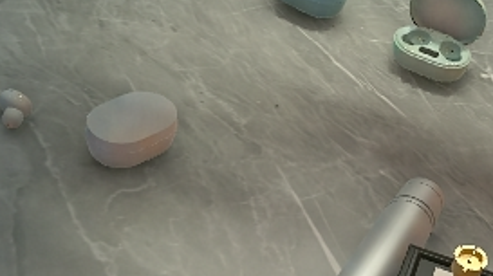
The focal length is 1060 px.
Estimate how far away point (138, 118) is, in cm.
65.1
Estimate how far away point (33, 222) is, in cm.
61.4
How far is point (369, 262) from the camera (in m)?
0.59
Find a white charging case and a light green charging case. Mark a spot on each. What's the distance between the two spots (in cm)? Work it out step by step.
White charging case: pixel (136, 116), depth ≈ 65.2 cm
Light green charging case: pixel (441, 18), depth ≈ 80.4 cm
Gap across the image ≈ 22.0 cm
Depth gap = 80.4 − 65.2 = 15.2 cm
Total distance = √(gap across the image² + depth gap²) = √(22.0² + 15.2²) = 26.7 cm
